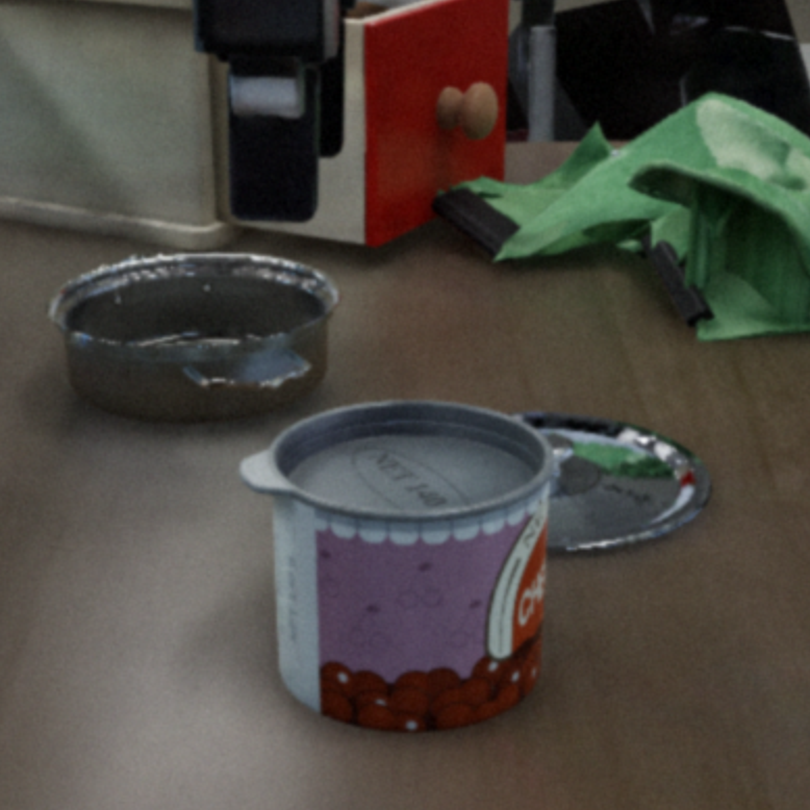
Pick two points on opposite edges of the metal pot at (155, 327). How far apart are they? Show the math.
Real size: about 8.6 cm
Edges: (65, 339), (326, 339)
Size in the image = 326 - 65 = 261 px
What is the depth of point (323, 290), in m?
0.596
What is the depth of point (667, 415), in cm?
55.6
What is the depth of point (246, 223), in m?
0.729
